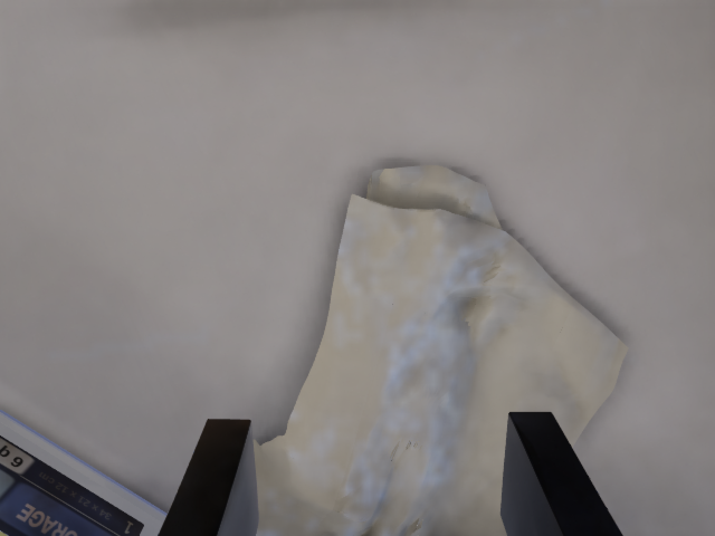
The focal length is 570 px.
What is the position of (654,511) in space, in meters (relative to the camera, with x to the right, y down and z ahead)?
(0.134, 0.110, 0.255)

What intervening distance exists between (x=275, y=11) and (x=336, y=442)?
0.153 m

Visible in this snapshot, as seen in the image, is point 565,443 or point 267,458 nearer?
point 565,443

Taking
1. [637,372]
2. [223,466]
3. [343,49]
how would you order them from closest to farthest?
[223,466] → [343,49] → [637,372]

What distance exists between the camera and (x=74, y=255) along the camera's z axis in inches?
8.71

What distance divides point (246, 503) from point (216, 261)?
14.3cm

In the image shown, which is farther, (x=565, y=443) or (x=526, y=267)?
(x=526, y=267)

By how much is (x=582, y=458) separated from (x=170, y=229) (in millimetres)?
199

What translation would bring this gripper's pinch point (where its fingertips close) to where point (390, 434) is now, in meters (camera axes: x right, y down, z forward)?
(0.008, 0.025, 0.102)

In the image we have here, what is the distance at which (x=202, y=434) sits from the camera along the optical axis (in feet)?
0.301

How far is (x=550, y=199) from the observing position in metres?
0.215

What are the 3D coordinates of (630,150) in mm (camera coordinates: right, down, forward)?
(102, -44, 210)

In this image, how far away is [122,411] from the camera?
24.0 cm

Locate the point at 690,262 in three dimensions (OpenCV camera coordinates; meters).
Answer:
(0.131, -0.002, 0.223)

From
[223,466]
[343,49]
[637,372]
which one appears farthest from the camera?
[637,372]

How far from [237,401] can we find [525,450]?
0.565 feet

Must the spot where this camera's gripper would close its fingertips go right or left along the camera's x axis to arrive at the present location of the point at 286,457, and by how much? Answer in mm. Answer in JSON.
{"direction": "left", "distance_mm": 30}

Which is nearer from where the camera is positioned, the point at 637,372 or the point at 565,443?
the point at 565,443

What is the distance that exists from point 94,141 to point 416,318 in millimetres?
135

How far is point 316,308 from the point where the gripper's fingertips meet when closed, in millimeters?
128

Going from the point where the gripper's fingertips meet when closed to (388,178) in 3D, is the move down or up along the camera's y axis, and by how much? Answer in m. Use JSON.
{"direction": "up", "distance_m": 0.069}

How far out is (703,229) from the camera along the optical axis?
0.718ft

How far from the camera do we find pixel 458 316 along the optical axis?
0.729ft

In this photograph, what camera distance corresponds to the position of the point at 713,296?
22.6cm

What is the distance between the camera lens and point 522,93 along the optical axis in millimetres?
205

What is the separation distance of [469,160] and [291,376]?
0.113 metres

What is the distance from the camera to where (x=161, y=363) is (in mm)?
234
